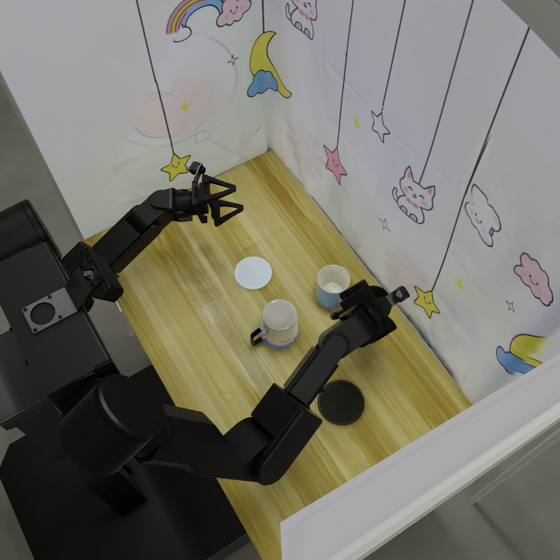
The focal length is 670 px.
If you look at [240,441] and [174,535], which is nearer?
[240,441]

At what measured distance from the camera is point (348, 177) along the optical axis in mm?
1637

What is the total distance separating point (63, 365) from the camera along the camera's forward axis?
1035 mm

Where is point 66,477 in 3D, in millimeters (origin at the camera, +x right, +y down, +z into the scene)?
(-636, 588, 1999)

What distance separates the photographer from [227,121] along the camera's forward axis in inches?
69.59

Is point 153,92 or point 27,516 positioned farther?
point 27,516

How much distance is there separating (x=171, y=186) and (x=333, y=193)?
0.449 meters

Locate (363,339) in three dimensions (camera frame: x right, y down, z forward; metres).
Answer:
(0.164, 0.117, 1.311)

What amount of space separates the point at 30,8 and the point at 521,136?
0.900m

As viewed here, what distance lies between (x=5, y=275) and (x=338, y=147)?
2.766ft

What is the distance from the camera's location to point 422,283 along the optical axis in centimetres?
157.9

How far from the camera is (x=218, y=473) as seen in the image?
3.961 feet

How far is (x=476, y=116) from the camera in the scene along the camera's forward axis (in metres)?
1.104

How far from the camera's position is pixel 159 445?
107.9cm

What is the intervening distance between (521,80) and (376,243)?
2.400 feet

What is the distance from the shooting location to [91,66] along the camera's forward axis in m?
1.417
